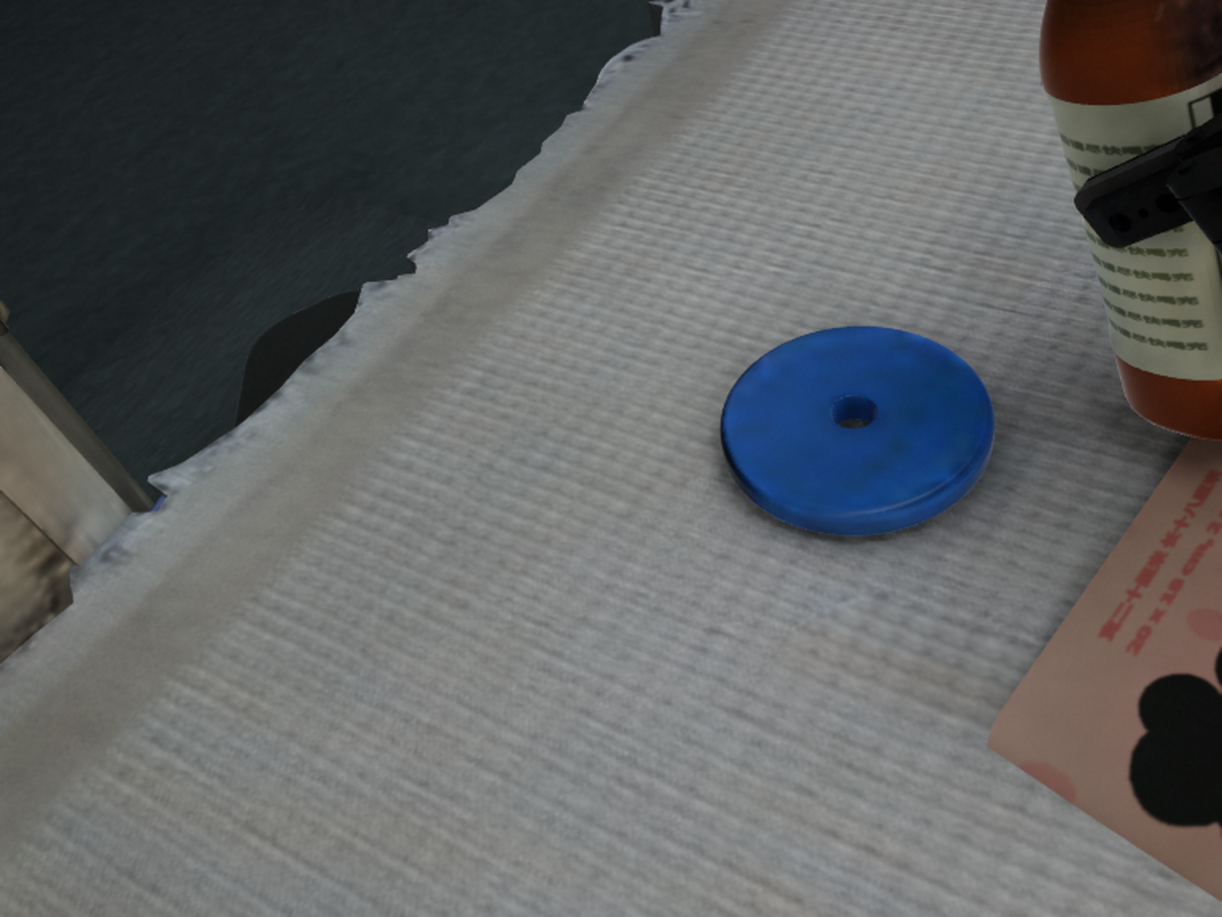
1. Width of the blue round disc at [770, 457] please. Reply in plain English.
My estimate is 10.4 centimetres.
